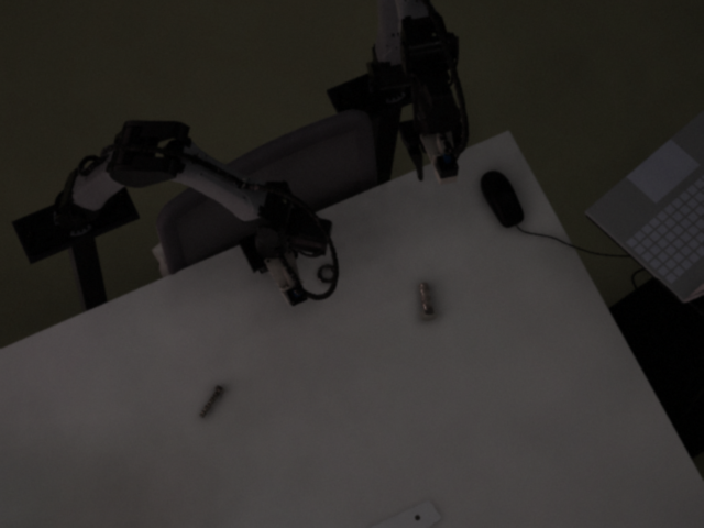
> What's the distance from my viewpoint to the large silver bolt seen at (427, 300)?
Options: 351 centimeters | 185 centimeters | 97 centimeters
351 centimeters
> What distance is there between the large silver bolt seen at (427, 300) and the black computer mouse seen at (496, 200)?
Options: 33 centimeters | 23 centimeters
23 centimeters
> How much distance lies between the point at (109, 392) and the point at (85, 51), point to point?
Options: 69 centimeters | 127 centimeters
127 centimeters
> how far between the point at (215, 141) and the point at (560, 215)
Options: 114 centimeters | 78 centimeters
78 centimeters
> Compute the depth of the black computer mouse seen at (496, 200) in camera coordinates.
Options: 764 centimeters | 357 centimeters | 1635 centimeters
357 centimeters
> Depth comparison between the point at (85, 51) and the point at (109, 392): which is farther?
Options: the point at (85, 51) | the point at (109, 392)
the point at (85, 51)
> Is the point at (682, 96) located more distant from the camera compared to the point at (345, 475)?
Options: Yes | No
Yes
